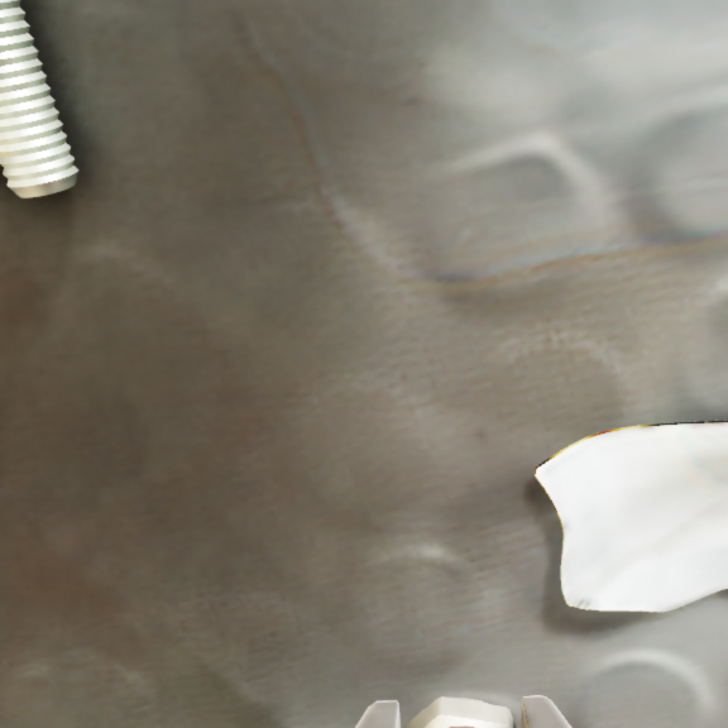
left or right from the gripper to the bent whitish strip at (635, 509)	right
the bent whitish strip at (635, 509) vertical displacement from gripper boresight, wrist camera	up 0.9 cm
the bent whitish strip at (635, 509) forward separation from the fingertips along the gripper's axis	3.6 cm
